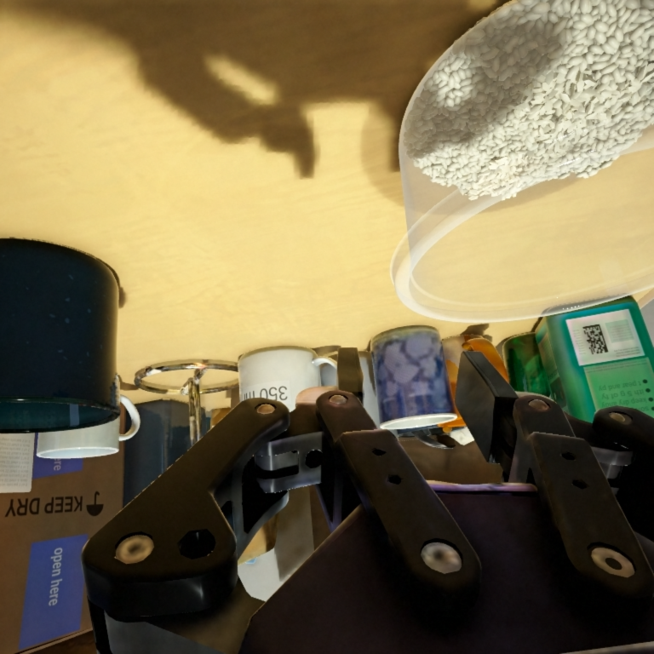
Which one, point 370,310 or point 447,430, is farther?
point 447,430

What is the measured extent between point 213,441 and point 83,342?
19.6 cm

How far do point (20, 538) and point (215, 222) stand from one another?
429 millimetres

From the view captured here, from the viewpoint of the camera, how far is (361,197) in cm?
26.1

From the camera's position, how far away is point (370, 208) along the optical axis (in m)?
0.27

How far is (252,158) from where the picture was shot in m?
0.22

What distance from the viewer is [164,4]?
15.0 centimetres

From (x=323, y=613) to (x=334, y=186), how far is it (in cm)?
21.5

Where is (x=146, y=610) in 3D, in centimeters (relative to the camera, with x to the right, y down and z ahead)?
(-2.8, 4.3, 7.3)

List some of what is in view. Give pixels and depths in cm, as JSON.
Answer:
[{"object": "metal paper towel holder", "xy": [192, 398], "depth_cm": 57.0}, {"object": "purple patterned mug", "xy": [408, 381], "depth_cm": 46.2}]

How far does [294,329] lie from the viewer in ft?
1.49

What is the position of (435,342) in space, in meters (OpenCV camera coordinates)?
(0.111, 0.016, 0.483)

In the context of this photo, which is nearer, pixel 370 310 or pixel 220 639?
pixel 220 639

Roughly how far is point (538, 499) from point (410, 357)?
1.241ft

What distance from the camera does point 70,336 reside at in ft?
0.85

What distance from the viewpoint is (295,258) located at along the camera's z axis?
32.0 cm

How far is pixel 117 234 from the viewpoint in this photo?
0.27 m

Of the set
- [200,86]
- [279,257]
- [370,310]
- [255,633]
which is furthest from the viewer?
[370,310]
